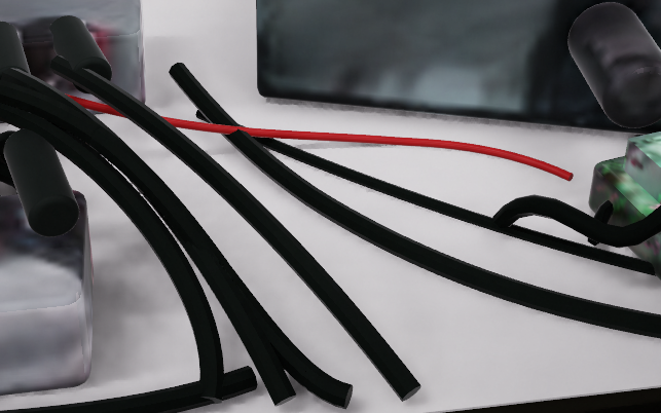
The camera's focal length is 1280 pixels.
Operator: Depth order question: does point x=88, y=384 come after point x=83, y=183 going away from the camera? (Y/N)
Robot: N.
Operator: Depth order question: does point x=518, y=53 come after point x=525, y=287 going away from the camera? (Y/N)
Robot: Y.
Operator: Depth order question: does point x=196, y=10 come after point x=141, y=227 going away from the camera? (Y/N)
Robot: Y.
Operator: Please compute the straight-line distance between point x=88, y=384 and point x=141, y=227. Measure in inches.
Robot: About 1.4 inches.
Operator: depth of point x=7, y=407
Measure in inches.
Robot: About 10.5 inches.
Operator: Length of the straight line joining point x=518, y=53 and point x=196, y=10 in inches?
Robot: About 4.8 inches.
